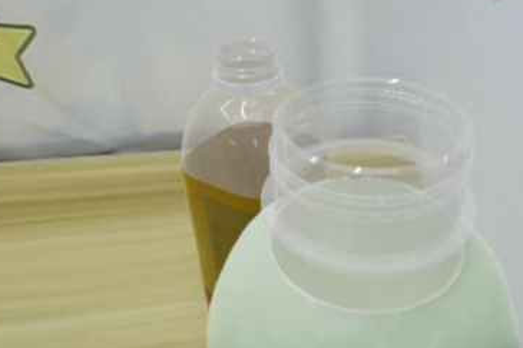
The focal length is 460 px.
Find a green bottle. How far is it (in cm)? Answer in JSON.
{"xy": [368, 264], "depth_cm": 7.2}
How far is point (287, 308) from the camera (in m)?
0.080
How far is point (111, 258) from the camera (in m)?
0.326
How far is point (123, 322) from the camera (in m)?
0.281
